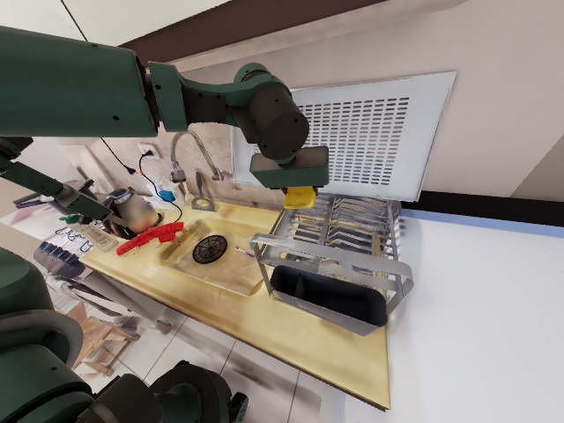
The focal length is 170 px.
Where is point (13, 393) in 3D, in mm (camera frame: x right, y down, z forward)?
(-279, 189, 177)

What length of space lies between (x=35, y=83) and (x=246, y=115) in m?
0.126

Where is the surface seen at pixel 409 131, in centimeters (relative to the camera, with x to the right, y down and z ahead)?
(32.3, -20.2, 43.2)

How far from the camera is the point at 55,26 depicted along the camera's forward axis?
31.2 centimetres

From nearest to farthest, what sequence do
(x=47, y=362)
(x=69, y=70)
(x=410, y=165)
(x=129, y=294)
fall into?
(x=69, y=70) → (x=47, y=362) → (x=410, y=165) → (x=129, y=294)

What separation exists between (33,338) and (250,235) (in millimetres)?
662

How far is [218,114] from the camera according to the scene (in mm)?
165

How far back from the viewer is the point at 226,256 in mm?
820

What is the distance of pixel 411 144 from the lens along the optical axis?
1.437ft

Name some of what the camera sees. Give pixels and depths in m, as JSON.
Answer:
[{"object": "white slotted panel", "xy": [419, 140], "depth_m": 0.430}, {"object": "red cloth", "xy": [161, 231], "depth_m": 0.826}, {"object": "yellow sink basin", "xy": [194, 223], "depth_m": 0.919}, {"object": "cutlery basket", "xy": [358, 300], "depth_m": 0.369}, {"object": "steel dish rack", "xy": [352, 257], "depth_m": 0.292}]

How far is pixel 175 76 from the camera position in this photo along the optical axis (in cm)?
12.9

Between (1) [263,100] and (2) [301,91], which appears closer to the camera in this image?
(1) [263,100]

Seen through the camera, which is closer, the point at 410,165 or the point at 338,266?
the point at 338,266

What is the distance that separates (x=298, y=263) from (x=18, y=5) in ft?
2.392

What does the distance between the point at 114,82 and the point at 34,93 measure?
0.129ft

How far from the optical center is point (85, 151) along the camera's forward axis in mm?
1154

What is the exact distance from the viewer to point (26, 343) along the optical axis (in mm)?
235

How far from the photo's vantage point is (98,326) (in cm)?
113.6
